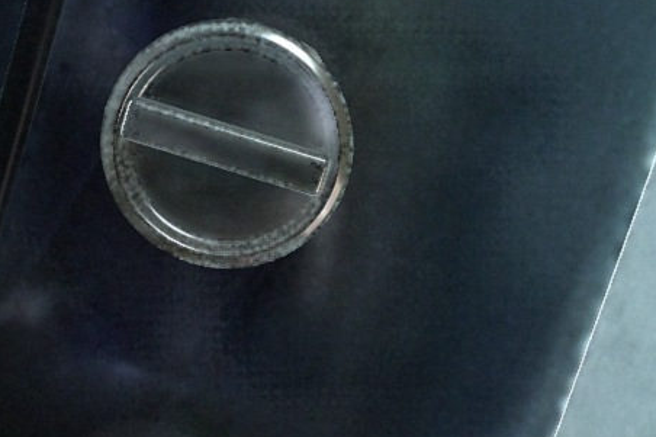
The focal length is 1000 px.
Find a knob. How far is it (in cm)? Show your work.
Position in the image: (214, 118)
Edges: (100, 143), (352, 143)
Size in the image = 352 - 100 = 252 px
Actual size ≈ 4.1 cm
Depth = focal length * actual size / size in the image = 1000 * 4.1 / 252 = 16.3 cm
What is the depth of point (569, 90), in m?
0.210
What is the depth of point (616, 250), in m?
0.215
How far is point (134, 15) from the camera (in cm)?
20.5
